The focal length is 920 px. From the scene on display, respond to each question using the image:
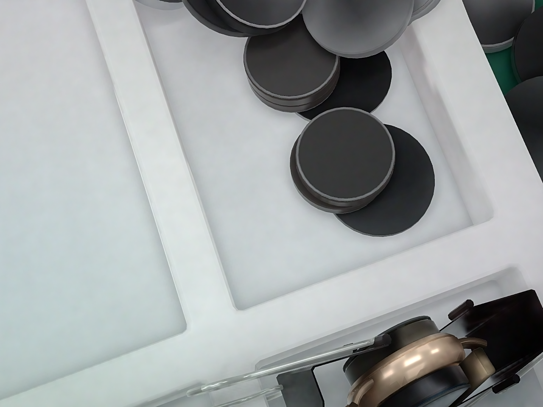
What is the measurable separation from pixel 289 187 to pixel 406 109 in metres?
0.052

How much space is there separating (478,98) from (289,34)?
70mm

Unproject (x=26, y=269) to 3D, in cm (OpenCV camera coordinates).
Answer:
(-8.8, 2.4, 33.2)

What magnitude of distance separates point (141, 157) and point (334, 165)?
0.066 m

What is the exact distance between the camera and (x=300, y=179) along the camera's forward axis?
32.2 cm

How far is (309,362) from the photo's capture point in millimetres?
284

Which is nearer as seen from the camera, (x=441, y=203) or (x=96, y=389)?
(x=96, y=389)

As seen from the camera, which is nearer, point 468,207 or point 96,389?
point 96,389

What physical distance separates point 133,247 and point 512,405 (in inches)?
5.58

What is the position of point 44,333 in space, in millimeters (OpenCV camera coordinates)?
(-80, 46, 326)

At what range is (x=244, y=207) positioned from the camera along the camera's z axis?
0.332 metres

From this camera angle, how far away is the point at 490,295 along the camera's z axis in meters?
0.319

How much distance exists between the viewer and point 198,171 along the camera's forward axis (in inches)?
13.26

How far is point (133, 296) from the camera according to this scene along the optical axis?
0.327m

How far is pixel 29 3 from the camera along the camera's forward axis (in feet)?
1.177

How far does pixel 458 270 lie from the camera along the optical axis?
0.300 meters

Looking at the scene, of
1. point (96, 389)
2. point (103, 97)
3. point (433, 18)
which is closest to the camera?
point (96, 389)
